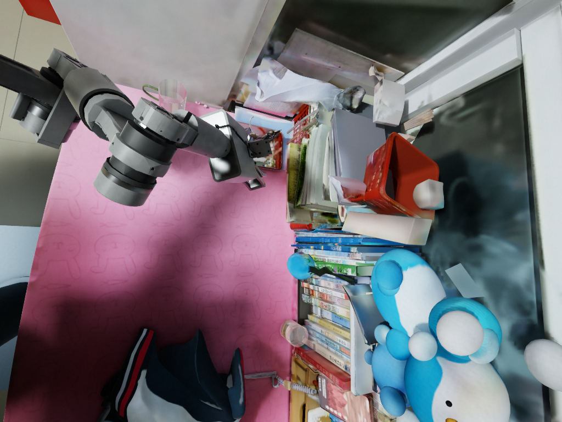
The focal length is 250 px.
between the large blue-white toy @ (417, 288) and the spot at pixel (196, 238) which is further from camera
The spot at pixel (196, 238).
Distance of the white crumpled sheet @ (290, 87) relative to the spot at pixel (219, 355)?
68.1 cm.
What distance is the spot at pixel (24, 14) from the camera at?
113.2 cm.
